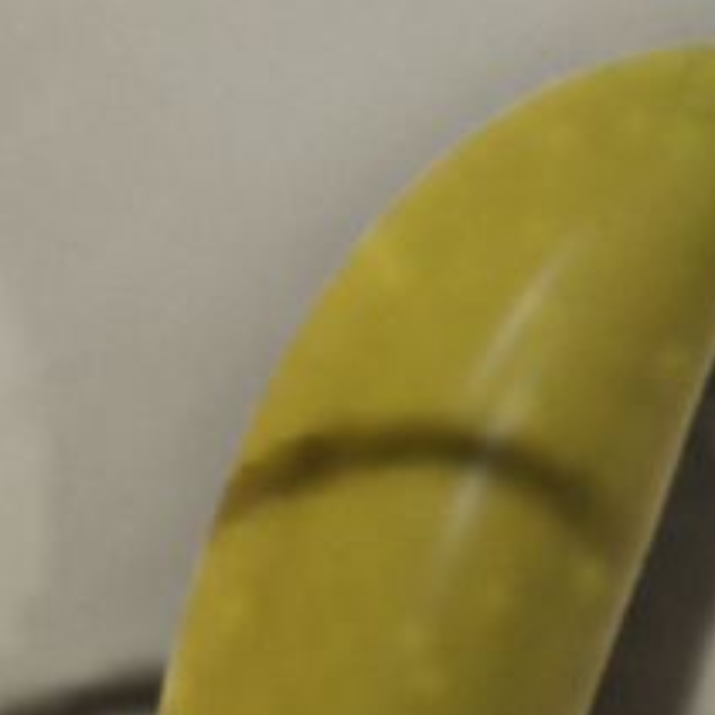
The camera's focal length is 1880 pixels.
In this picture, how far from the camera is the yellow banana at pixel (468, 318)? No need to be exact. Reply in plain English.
Estimated at 14 cm.
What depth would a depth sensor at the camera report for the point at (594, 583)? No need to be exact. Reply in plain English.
I'd say 15 cm.
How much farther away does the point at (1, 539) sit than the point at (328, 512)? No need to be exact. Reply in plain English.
Around 5 cm, I think.
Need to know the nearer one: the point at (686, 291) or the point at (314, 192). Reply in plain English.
It looks like the point at (686, 291) is nearer.
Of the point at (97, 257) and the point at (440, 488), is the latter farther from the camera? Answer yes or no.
No
